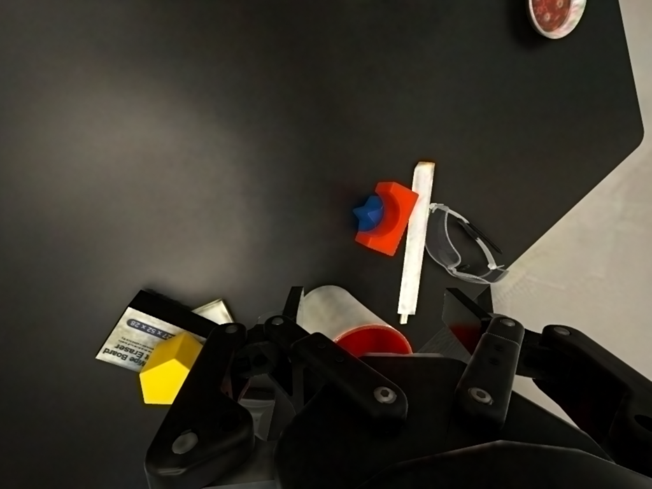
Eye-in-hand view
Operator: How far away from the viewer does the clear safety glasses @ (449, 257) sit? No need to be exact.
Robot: The camera is 30cm from the clear safety glasses @ (449, 257).
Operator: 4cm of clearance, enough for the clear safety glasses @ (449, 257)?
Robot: No
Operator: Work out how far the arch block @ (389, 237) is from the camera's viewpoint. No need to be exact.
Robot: Approximately 23cm.
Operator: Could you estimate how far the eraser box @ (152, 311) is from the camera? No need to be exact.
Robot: I'd estimate 23cm.
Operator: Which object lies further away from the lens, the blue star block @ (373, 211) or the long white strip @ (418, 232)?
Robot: The long white strip, by depth.
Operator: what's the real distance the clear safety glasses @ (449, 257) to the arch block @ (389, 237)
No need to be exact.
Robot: About 11cm, straight-line.
